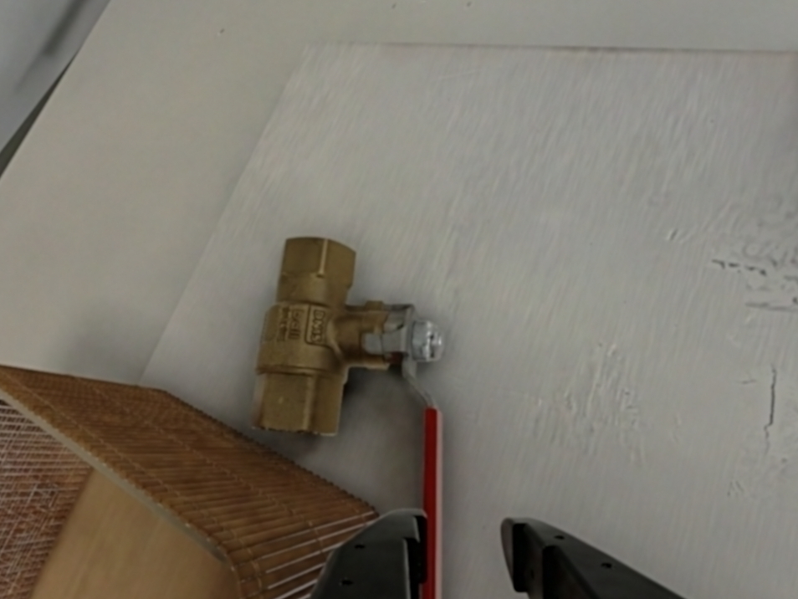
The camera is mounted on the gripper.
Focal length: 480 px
Compute the lateral displacement of the brass ball valve seen at 314,330 from the center of the fingertips. Give it in centimetres. Reply in plain English.
Answer: 2.8 cm to the left, more or less.
What vertical jog, in the end effector's frame, puts the fingertips in line with the spot at 302,401, in centimetres? Reply in plain English.
Answer: The spot at 302,401 is 1.4 cm up.
vertical offset, wrist-cam image, gripper line to the brass ball valve seen at 314,330
Give it in centimetres. Reply in plain English.
Answer: Shift 3.4 cm up to line up.
From the camera, how far is the brass ball valve seen at 314,330, in centimetres? Reply in plain English.
Answer: 14.7 cm.
you're the gripper. is the spot at 790,8 less than 9.1 cm from your fingertips? Return a boolean.
Answer: False
How far across, left or right, is the spot at 302,401 from the jaws, in centimetres? Reply in plain English.
Answer: About 3.0 cm to the left, I think.
Approach-axis distance from fingertips to the spot at 302,401, please. Give it in centimetres. Reply in plain English.
Answer: Approx. 4.5 cm.
